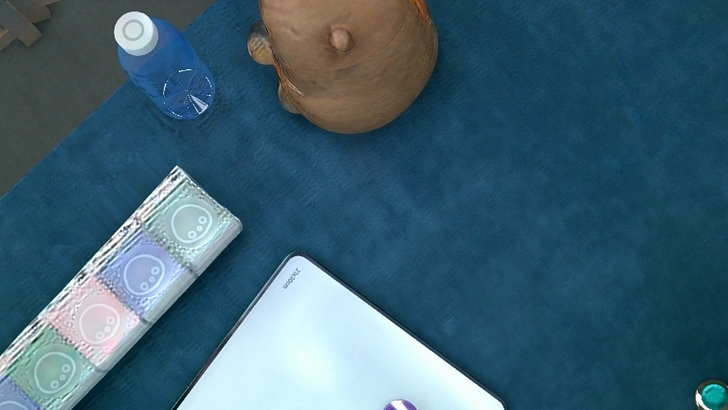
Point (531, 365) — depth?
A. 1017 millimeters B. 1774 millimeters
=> A
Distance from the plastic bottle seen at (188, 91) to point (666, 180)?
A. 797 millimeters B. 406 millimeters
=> B
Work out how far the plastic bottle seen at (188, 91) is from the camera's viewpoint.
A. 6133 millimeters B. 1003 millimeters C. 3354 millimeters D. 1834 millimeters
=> B
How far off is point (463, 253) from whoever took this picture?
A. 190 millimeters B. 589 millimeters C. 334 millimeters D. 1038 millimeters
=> D
